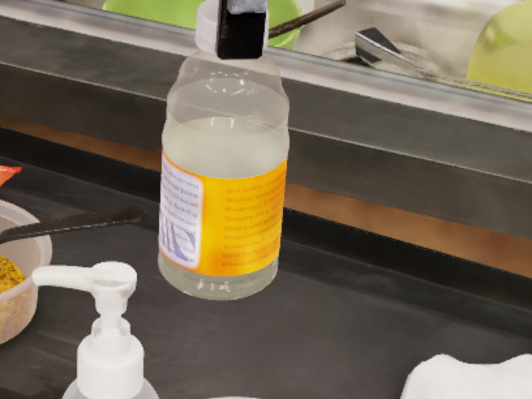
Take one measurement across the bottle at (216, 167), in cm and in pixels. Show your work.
Real size ≈ 5.9 cm
Edge pixels: (161, 163), (285, 172)
Size in pixels = √((285 - 161)² + (172 - 163)²) = 124 px
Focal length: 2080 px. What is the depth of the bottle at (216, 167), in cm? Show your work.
Distance = focal length · real size / size in pixels = 2080 · 5.9 / 124 = 99.0 cm
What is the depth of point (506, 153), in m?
1.26
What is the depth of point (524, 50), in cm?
152.5
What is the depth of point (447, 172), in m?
1.25
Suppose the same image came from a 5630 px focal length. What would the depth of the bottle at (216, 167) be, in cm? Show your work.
Distance = focal length · real size / size in pixels = 5630 · 5.9 / 124 = 267.9 cm
